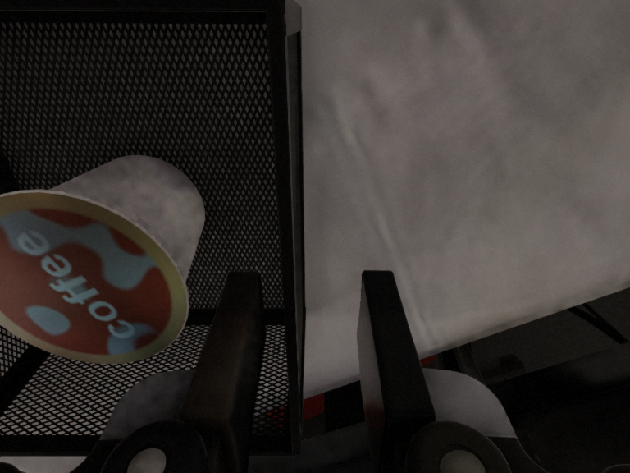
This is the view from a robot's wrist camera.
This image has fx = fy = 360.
**What's the distance to the black mesh box at x=23, y=370 from the camera position?**
12.5 cm

**Say the depth of the small white cup at x=89, y=263.**
8.0 cm

**What depth would a depth sensor at the camera report for the spot at pixel x=285, y=205?**
6.1 cm

